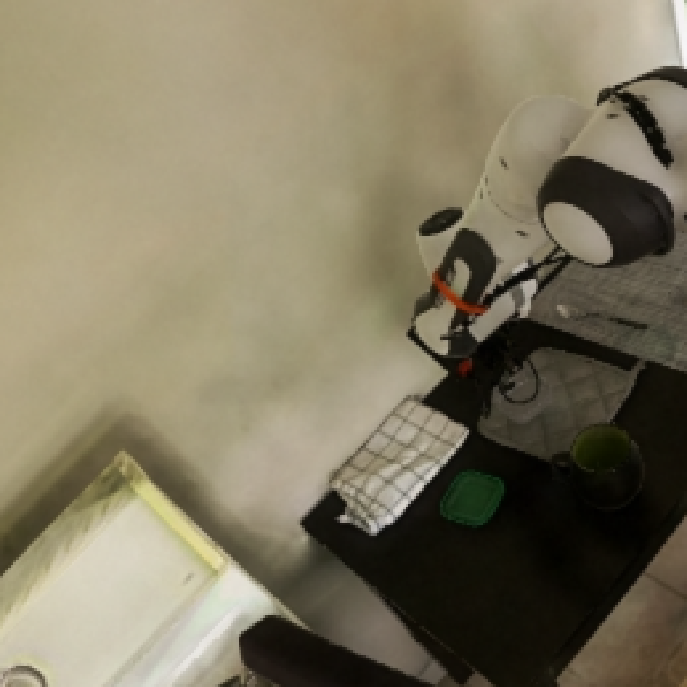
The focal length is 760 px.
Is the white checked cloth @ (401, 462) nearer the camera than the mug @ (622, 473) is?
no

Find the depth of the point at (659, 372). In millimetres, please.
1158 mm

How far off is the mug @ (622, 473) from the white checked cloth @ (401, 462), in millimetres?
393 mm

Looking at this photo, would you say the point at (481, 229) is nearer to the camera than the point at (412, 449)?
yes

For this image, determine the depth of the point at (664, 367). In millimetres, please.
1160 mm

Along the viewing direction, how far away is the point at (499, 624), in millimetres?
971 mm

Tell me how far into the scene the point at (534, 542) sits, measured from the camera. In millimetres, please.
1040 mm

